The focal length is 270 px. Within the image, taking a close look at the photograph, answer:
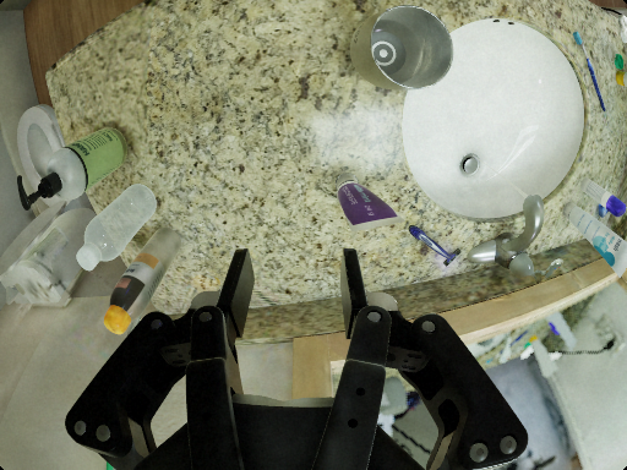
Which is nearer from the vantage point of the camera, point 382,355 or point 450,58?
point 382,355

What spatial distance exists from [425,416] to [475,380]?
326mm

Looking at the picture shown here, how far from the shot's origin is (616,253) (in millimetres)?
256

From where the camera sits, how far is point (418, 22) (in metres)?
0.192

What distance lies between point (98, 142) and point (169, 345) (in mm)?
327

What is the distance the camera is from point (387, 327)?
8.1cm

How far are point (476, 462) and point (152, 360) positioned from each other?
0.112 metres

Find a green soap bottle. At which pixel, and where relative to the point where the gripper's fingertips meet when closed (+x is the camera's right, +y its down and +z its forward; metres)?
[69,168], offset (-0.268, -0.089, 0.076)

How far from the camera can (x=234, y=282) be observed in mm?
103

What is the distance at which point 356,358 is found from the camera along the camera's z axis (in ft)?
0.236

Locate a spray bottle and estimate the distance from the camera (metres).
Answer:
(141, 279), 0.298 metres

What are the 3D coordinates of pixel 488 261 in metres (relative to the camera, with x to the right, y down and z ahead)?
(0.329, 0.050, 0.431)

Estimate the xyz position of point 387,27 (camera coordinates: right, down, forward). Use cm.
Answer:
(8.5, -23.7, 23.4)

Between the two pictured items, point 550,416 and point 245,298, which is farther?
point 550,416

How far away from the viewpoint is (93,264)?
9.29 inches

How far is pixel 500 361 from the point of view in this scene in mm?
318

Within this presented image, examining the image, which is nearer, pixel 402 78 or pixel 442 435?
pixel 442 435

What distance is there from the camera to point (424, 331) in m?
0.079

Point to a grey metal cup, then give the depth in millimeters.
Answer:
(377, 49), 256 millimeters

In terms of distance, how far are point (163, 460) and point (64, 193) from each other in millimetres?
327
